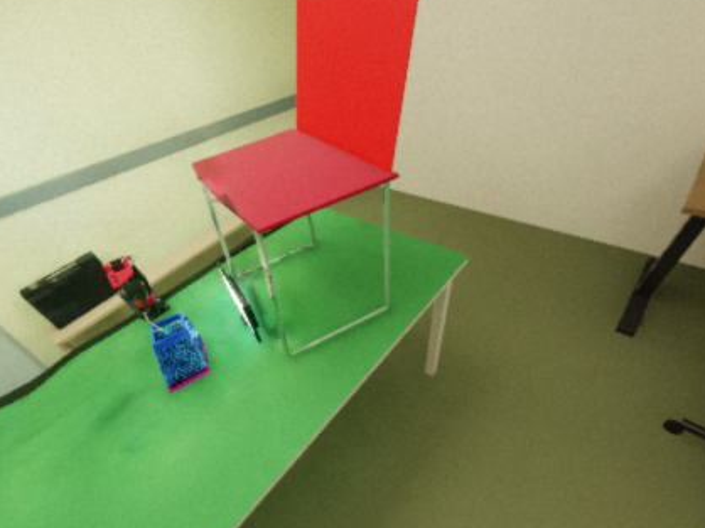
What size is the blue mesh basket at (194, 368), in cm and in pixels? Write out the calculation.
Physical span ≈ 21.0 cm
Opposite edges: (167, 317), (192, 382)
Span in the image = √((192 - 167)² + (382 - 317)²) = 70 px
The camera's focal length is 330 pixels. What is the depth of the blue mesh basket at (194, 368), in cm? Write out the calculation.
Distance = focal length · physical span / span in the image = 330 · 21.0 / 70 = 99.0 cm
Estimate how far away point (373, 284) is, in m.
1.169
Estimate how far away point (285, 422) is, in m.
0.869
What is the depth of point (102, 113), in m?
1.803
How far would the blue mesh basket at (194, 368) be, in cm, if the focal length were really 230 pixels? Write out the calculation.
Distance = focal length · physical span / span in the image = 230 · 21.0 / 70 = 69.0 cm
